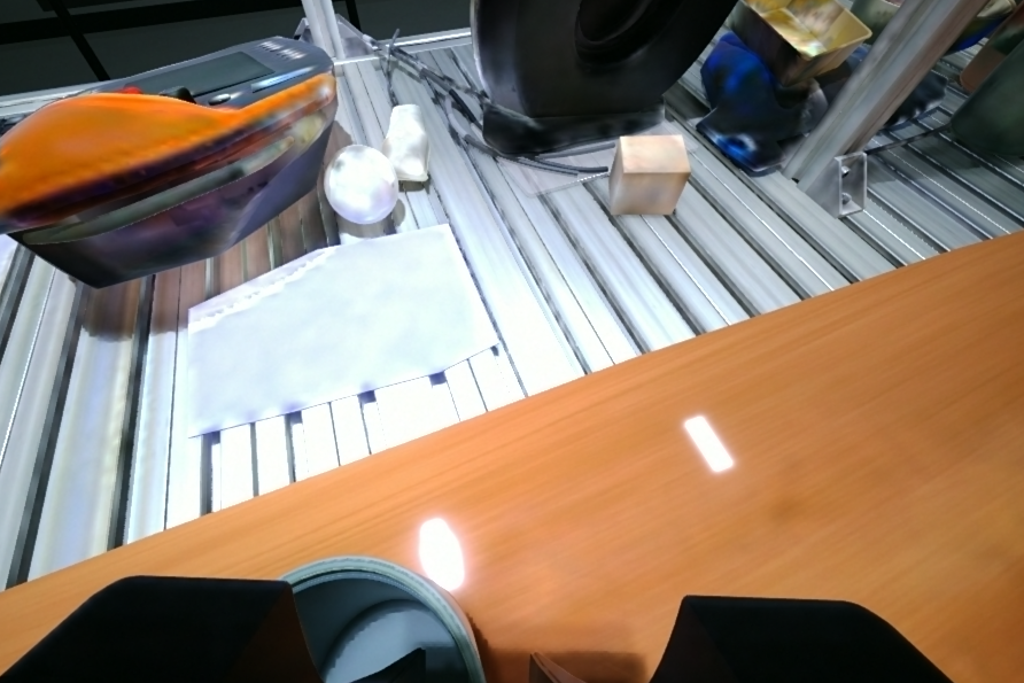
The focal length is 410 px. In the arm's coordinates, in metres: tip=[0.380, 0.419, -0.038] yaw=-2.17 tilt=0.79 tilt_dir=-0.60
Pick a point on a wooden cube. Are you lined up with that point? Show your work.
Wooden cube: pixel (654, 169)
Where the gripper would land if lowered vertically: (477, 648)
Gap right in the picture ≈ 0.125 m
Gap up in the picture ≈ 0.292 m
Picture right, in the arm's axes = (cos(yaw), sin(yaw)) = (cos(-2.17), sin(-2.17)) = (-0.564, -0.826)
Picture up, in the arm's axes = (-sin(yaw), cos(yaw)) = (0.826, -0.564)
Move = gap right × picture right + gap up × picture up = 0.125 × (-0.564, -0.826) + 0.292 × (0.826, -0.564) = (0.171, -0.268) m
New position = tip + move = (0.380, 0.419) + (0.171, -0.268) = (0.551, 0.151) m
Distance to move = √(0.171² + (-0.268)²) = 0.318 m
Lined up (within 0.02 m)? 0.318 ≥ 0.02, so no
